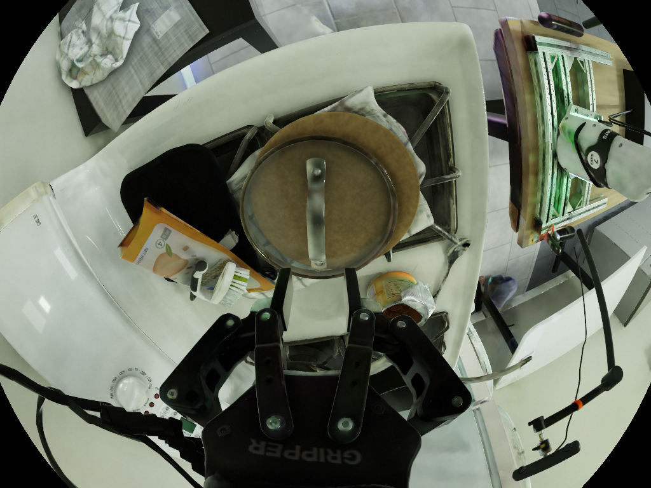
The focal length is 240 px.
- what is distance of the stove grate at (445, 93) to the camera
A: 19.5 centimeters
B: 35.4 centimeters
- A
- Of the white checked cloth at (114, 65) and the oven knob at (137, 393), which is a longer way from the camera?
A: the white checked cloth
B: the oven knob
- A
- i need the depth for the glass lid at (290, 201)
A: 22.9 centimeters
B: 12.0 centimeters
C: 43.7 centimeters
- A
